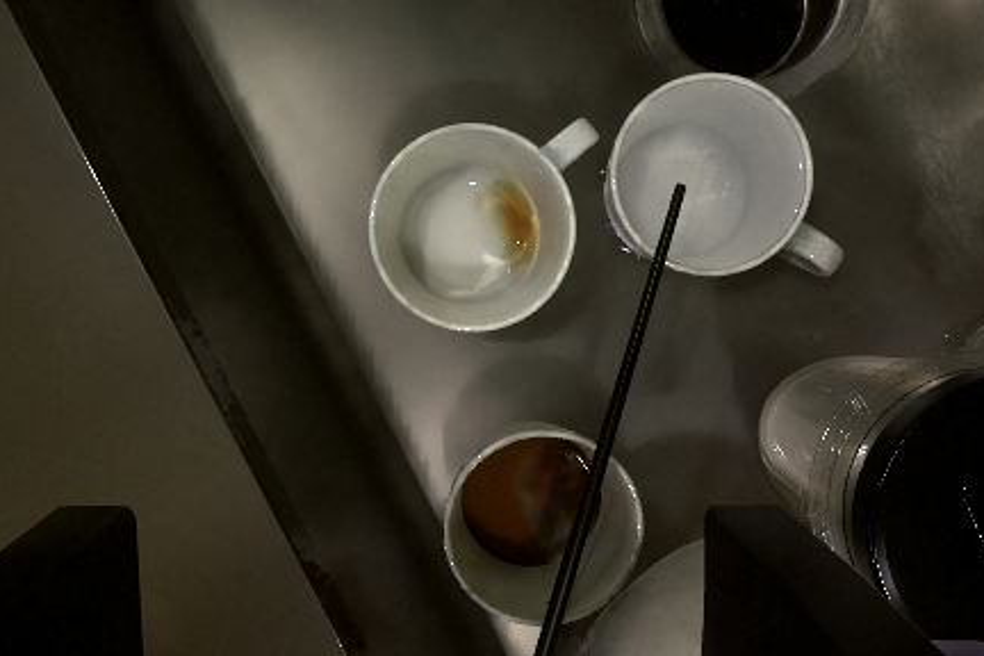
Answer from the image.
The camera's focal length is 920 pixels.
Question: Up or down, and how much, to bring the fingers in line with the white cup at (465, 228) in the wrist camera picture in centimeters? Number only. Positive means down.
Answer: -3.0

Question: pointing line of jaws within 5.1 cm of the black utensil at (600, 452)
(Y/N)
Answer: N

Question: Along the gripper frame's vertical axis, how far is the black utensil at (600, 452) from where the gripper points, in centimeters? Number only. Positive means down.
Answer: +6.5

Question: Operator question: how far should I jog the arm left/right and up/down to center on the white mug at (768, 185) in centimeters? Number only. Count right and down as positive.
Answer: +13.7, -5.0

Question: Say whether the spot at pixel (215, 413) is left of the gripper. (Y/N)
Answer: Y

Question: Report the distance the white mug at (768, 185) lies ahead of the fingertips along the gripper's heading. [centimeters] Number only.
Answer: 31.5

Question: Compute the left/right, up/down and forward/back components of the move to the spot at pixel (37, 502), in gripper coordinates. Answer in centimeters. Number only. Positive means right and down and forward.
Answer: -13.4, +5.4, +19.3

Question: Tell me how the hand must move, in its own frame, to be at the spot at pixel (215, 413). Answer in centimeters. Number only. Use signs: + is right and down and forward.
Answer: -7.5, +2.5, +19.2

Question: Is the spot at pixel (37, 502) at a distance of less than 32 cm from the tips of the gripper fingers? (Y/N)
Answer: Y

